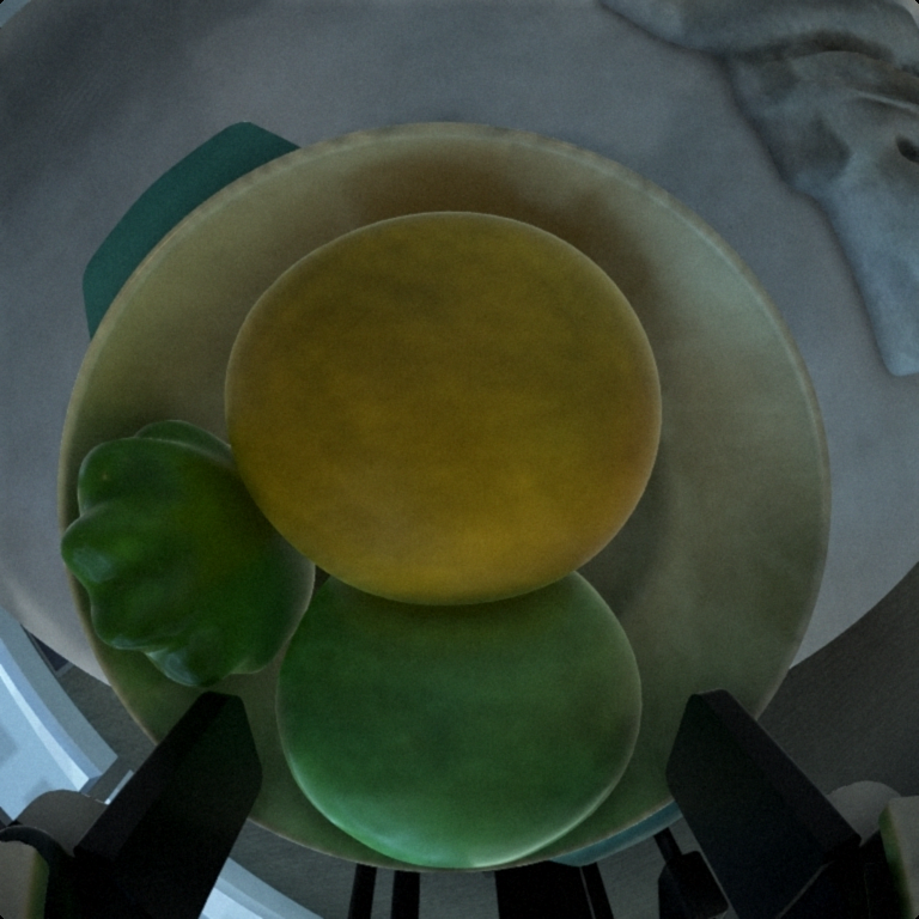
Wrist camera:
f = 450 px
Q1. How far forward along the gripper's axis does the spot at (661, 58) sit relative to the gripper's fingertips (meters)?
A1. 0.05 meters

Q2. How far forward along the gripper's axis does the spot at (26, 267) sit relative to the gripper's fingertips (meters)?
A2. 0.05 meters

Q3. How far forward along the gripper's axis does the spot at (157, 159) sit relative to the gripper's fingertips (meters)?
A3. 0.05 meters

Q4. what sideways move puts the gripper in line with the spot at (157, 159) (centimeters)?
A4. 10 centimeters to the left

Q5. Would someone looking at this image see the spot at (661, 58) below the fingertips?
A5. No

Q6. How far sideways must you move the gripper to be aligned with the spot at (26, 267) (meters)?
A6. 0.16 meters to the left

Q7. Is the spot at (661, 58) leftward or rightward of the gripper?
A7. Right

